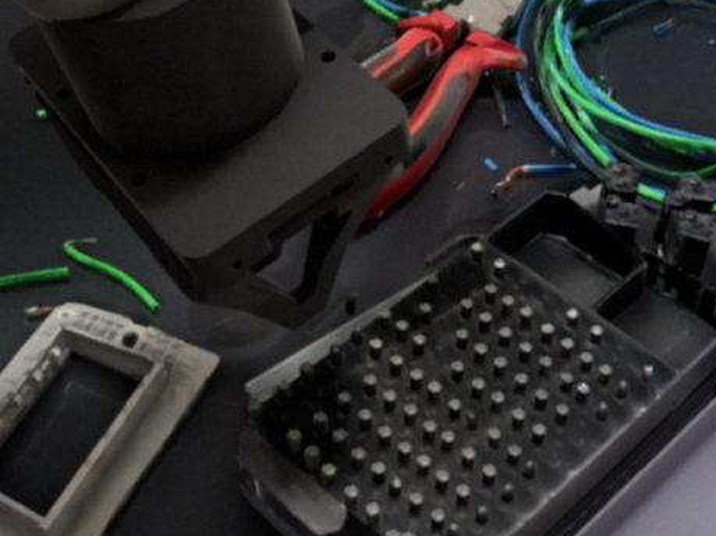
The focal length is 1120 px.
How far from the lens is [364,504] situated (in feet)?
1.09

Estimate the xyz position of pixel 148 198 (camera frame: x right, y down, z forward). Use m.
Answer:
(-0.049, -0.016, 0.268)

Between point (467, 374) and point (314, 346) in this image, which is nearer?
point (467, 374)

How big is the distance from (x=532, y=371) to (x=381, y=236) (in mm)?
121

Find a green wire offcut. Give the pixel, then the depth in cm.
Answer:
[52, 276], 44.4 cm

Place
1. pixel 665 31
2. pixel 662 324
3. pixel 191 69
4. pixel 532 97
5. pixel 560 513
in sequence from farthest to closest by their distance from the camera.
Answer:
pixel 665 31, pixel 532 97, pixel 662 324, pixel 560 513, pixel 191 69

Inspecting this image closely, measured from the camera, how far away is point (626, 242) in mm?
405

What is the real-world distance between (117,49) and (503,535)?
0.17 metres

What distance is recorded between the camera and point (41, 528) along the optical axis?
36.2 centimetres

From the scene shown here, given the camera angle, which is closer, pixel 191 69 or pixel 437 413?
pixel 191 69

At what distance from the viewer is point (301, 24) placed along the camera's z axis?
0.962 feet

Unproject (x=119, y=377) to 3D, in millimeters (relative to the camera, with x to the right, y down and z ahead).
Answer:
(-87, 40, 416)

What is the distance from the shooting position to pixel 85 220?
0.47 m

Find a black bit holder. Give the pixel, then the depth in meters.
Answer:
(420, 443), 0.346 meters

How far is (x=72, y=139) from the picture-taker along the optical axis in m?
0.29

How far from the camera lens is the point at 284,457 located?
34.2 centimetres

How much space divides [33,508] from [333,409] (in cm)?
11.0

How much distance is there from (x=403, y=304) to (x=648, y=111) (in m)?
0.20

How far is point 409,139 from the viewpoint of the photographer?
10.86 inches
